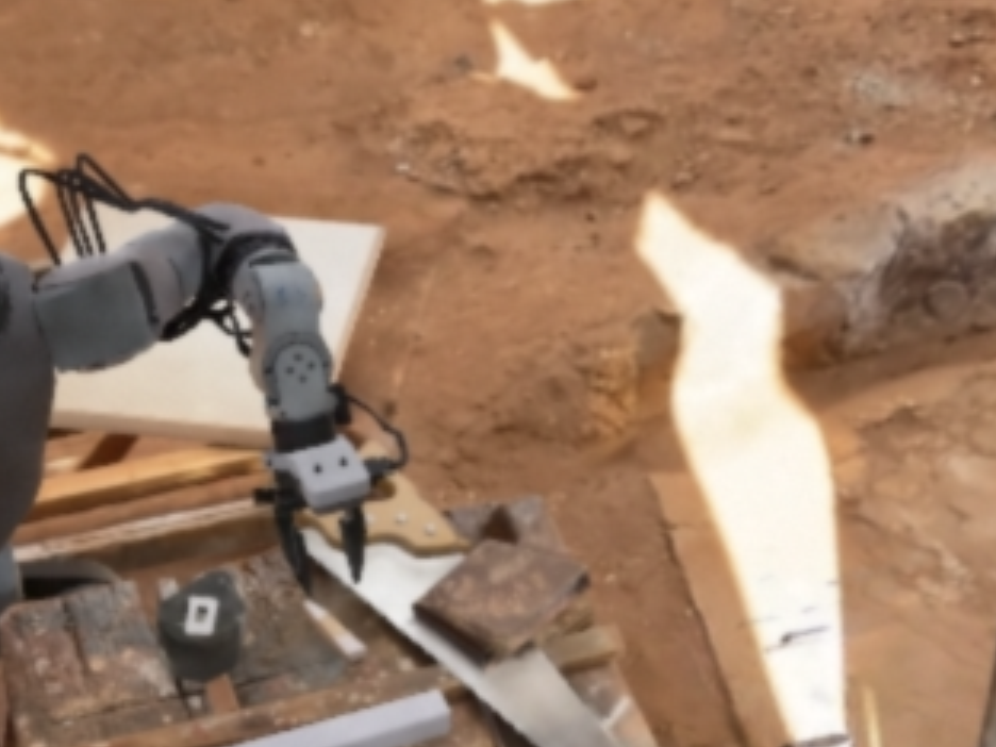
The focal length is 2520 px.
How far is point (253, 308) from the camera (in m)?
1.933
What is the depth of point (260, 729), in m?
1.939
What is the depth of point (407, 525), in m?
2.116
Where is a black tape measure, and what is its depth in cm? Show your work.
Pixel: (196, 630)
Edges: (201, 574), (201, 682)
Size in pixels = 682 - 574 = 108 px
Physical size ≈ 8.9 cm
Depth = focal length × physical size / size in pixels = 2520 × 8.9 / 108 = 207.7 cm
